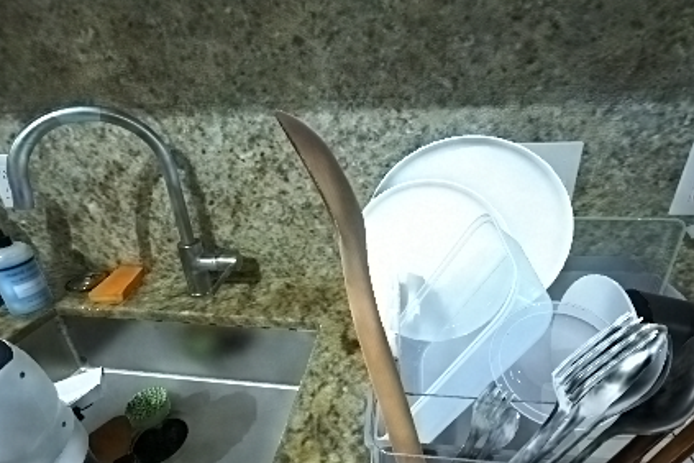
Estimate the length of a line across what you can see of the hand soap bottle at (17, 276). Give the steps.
Actual size ≈ 12.7 cm
Opposite edges: (3, 248), (35, 311)
Size in the image = √((35 - 3)² + (311 - 248)²) = 71 px
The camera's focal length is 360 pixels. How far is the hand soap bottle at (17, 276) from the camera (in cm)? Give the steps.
Distance from the camera = focal length · actual size / size in the image = 360 · 12.7 / 71 = 64.4 cm
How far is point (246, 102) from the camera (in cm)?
58.6
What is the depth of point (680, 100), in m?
0.492
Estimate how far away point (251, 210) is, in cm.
66.8
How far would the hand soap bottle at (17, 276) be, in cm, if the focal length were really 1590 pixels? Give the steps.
Distance from the camera = focal length · actual size / size in the image = 1590 · 12.7 / 71 = 284.4 cm
